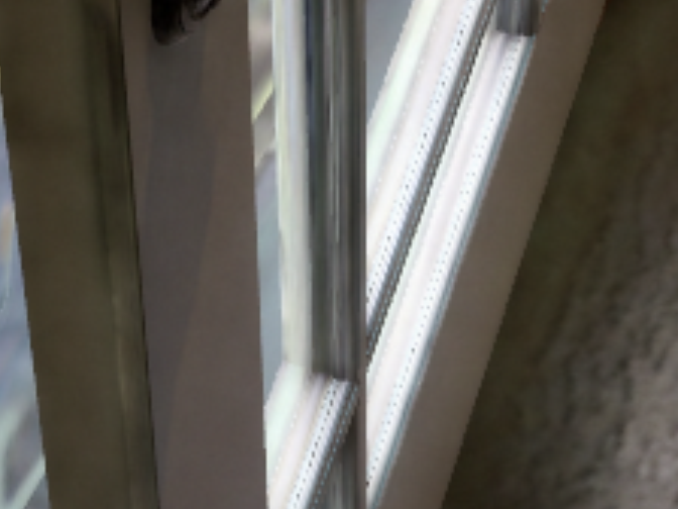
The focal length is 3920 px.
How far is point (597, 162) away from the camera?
2378 millimetres

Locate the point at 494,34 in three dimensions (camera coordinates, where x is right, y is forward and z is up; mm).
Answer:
(86, 2157, 121)

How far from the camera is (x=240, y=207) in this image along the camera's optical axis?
4.862 ft

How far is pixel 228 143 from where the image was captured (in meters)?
1.435

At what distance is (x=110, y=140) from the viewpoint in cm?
128.7

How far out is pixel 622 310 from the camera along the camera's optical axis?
2.310 m

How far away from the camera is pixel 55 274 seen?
4.450 ft

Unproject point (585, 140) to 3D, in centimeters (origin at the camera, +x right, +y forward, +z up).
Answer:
(15.0, 238.8, 6.9)

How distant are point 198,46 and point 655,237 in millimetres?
1020

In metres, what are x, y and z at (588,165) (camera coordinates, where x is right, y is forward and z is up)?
(0.152, 2.377, 0.054)

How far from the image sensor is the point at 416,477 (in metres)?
2.082

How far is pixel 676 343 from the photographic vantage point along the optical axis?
229.5 cm

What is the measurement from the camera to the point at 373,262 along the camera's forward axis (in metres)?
1.905
